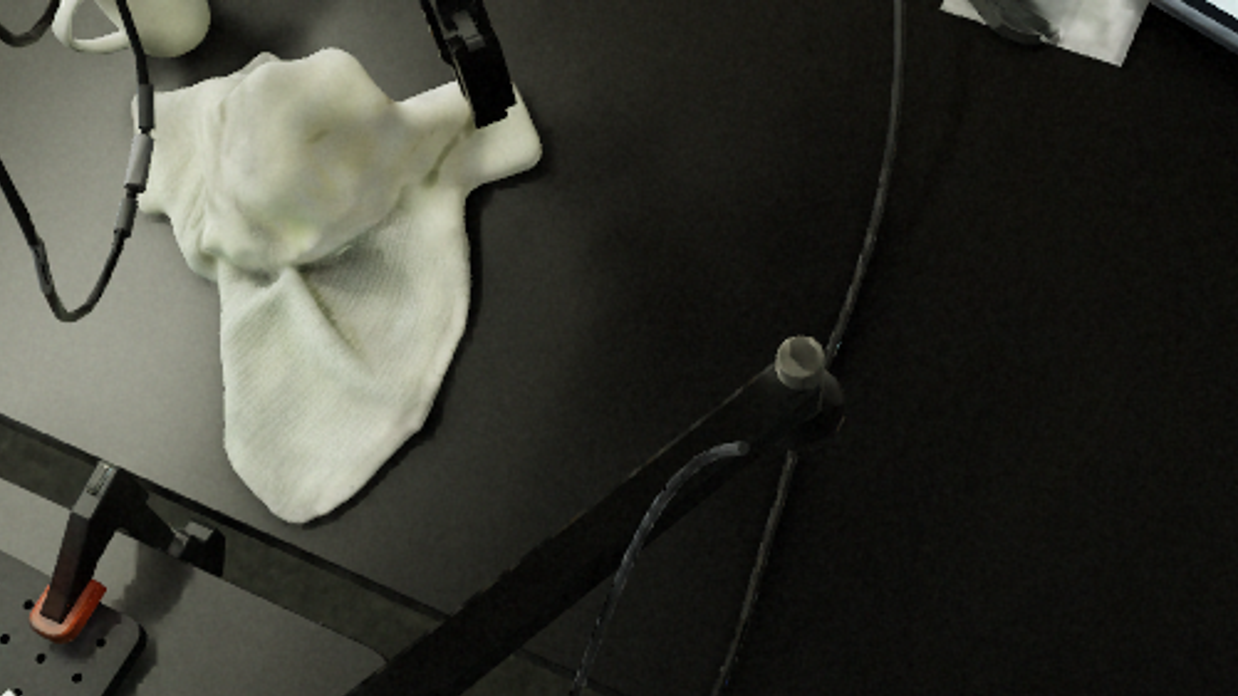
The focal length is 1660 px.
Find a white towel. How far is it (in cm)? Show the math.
Position in the image: (323, 372)
Opposite edges: (299, 59), (426, 416)
Apparent size = sqrt((426 - 299)^2 + (416 - 59)^2) = 379 px
Real size ≈ 23.8 cm
Depth = focal length * real size / apparent size = 1660 * 23.8 / 379 = 104.2 cm
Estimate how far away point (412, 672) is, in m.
0.555
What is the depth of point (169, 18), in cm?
114.1
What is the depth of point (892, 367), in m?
1.067
